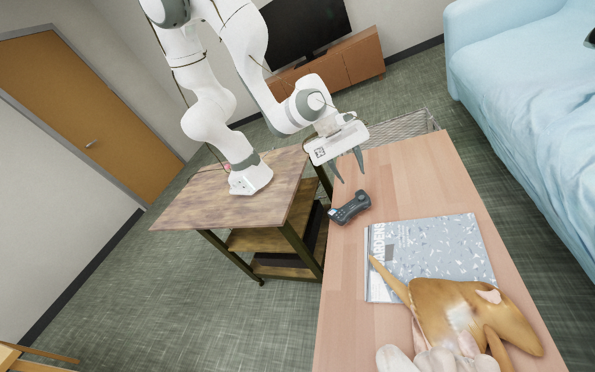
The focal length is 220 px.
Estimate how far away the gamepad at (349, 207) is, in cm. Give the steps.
True size ≈ 14.9 cm
Edges: (332, 220), (368, 195)
Apparent size = sqrt((368 - 332)^2 + (220 - 195)^2) = 44 px
Distance from the camera = focal length * true size / apparent size = 220 * 14.9 / 44 = 74.5 cm
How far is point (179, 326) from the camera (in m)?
1.401
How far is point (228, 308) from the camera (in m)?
1.334
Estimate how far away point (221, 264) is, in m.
1.629
